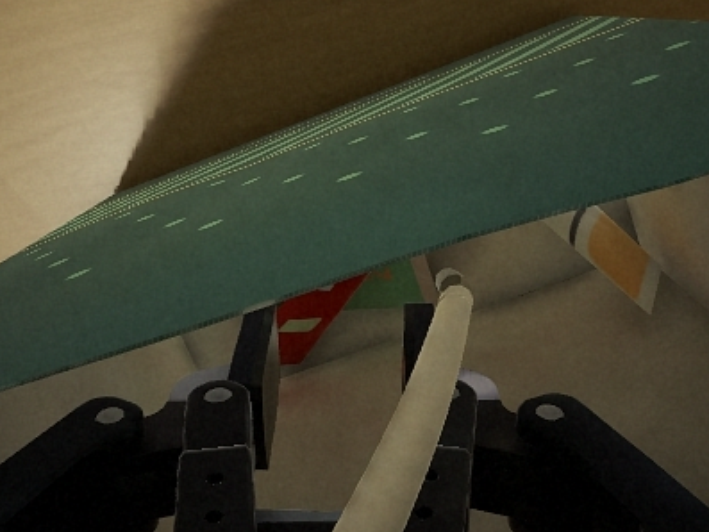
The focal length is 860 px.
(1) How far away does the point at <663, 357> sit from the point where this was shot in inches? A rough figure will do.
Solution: approximately 11 inches
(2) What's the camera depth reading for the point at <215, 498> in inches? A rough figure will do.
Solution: approximately 5 inches
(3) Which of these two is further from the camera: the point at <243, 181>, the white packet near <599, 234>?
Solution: the white packet near <599, 234>
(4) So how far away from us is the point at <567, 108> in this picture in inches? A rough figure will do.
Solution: approximately 7 inches
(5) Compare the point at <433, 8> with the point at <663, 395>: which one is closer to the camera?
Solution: the point at <663, 395>
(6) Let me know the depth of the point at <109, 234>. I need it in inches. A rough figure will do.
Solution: approximately 9 inches
